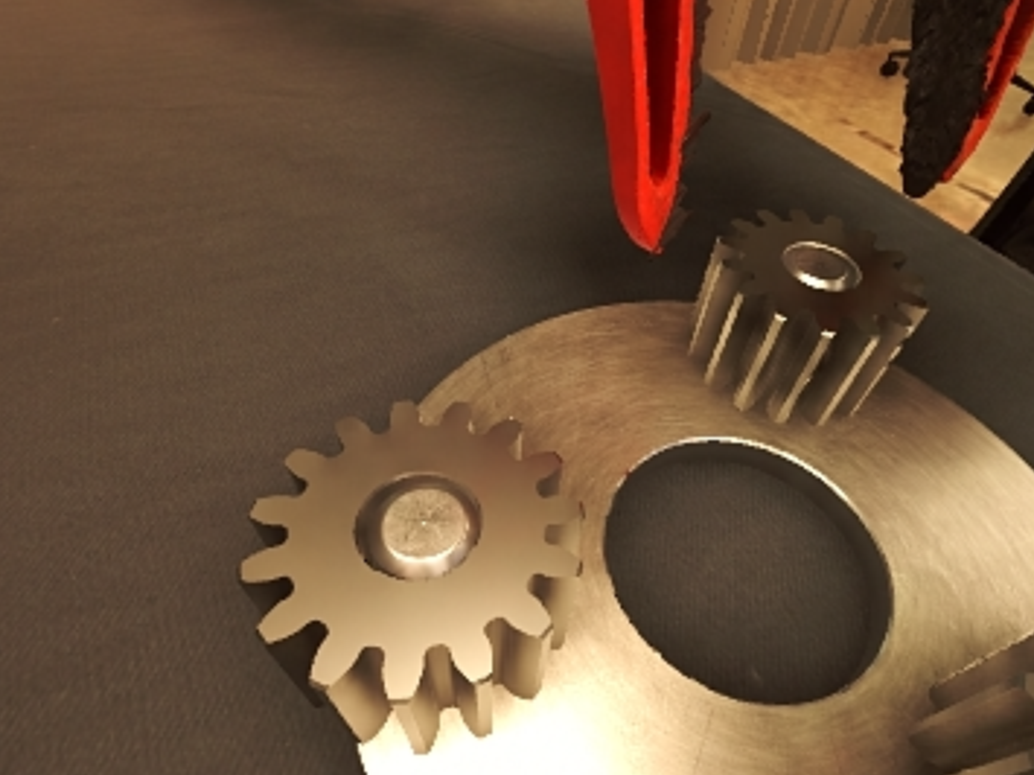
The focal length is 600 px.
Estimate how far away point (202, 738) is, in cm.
8.8
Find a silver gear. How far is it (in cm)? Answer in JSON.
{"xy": [747, 330], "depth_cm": 12.0}
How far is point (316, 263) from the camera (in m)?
0.16
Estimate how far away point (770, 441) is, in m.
0.12
